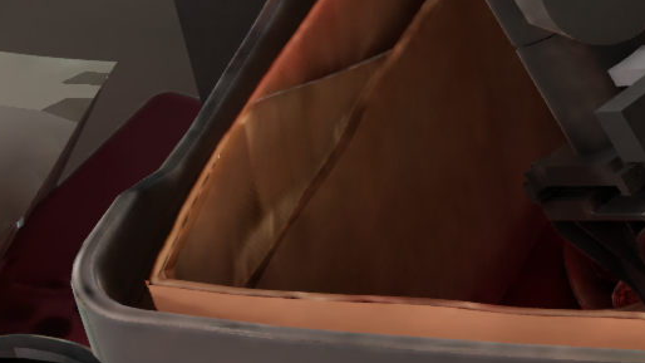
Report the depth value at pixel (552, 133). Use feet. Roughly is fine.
8
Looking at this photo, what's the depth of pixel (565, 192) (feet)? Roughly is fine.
8
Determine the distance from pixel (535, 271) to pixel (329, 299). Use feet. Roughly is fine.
1
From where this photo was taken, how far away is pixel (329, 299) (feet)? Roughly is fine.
7
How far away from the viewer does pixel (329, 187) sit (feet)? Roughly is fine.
8
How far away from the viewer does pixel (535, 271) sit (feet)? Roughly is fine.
8
